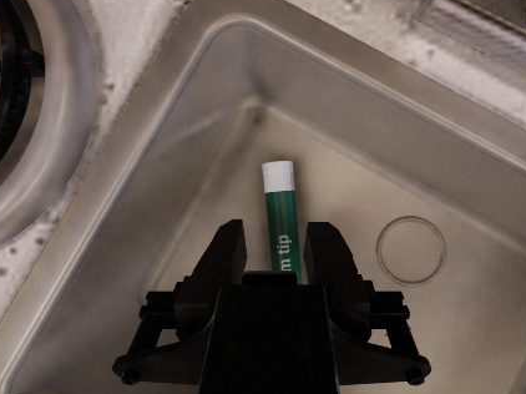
<question>Is the surface at [99, 51] to the gripper's left or to its right?
A) left
B) right</question>
<answer>A</answer>
<question>how much further forward from the gripper tips to the green marker near [284, 195]</question>
<answer>19 millimetres.</answer>
<question>How far do the fingertips need to slide left or right to match up with the green marker near [284, 195]?</question>
<answer>Right by 5 millimetres.</answer>
